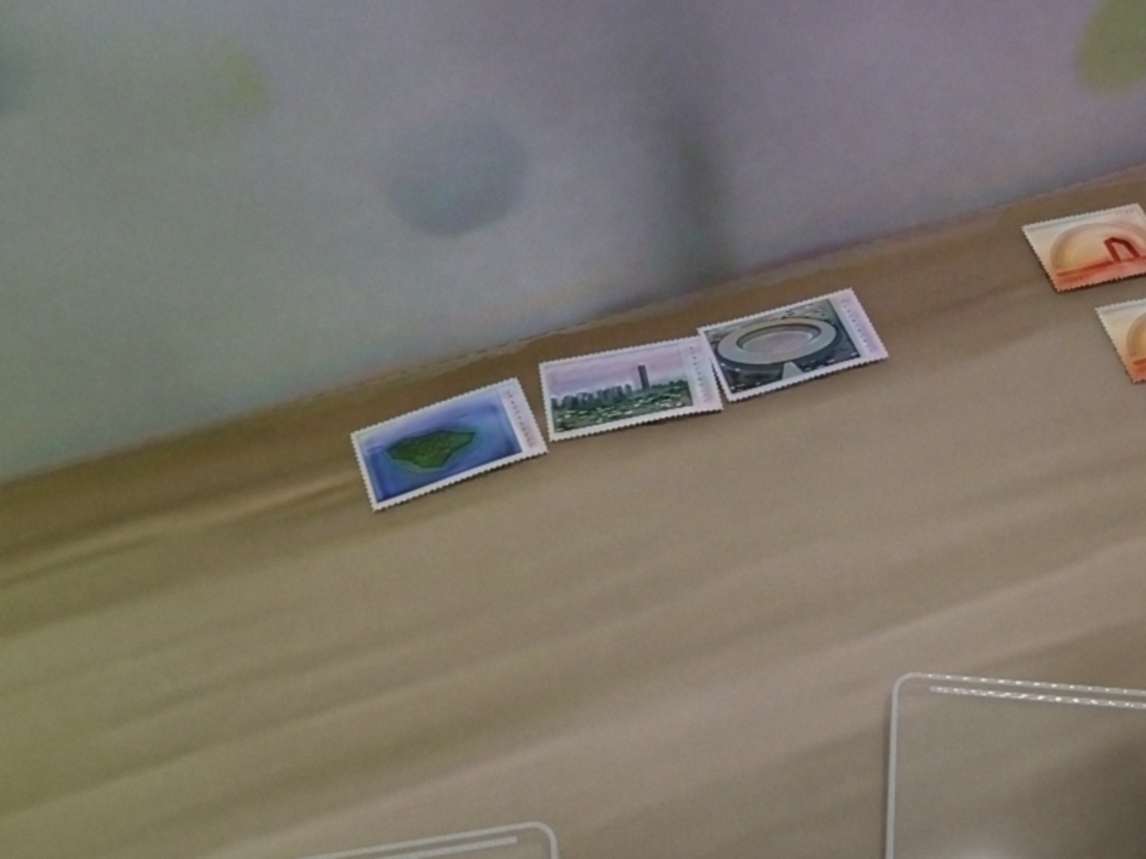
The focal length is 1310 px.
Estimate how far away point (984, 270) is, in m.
0.416
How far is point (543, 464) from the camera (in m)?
0.373
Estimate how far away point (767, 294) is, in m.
0.412
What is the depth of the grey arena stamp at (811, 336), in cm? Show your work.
Real span ≈ 5.0 cm
Endpoints: (713, 365), (868, 320)
Span in pixels = √((868 - 713)² + (365 - 320)²) = 161 px
Distance = focal length × real span / span in pixels = 1310 × 5.0 / 161 = 40.7 cm
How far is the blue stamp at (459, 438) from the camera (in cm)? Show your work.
Real span ≈ 5.1 cm
Endpoints: (361, 472), (532, 413)
Span in pixels = √((532 - 361)² + (472 - 413)²) = 181 px
Distance = focal length × real span / span in pixels = 1310 × 5.1 / 181 = 36.9 cm
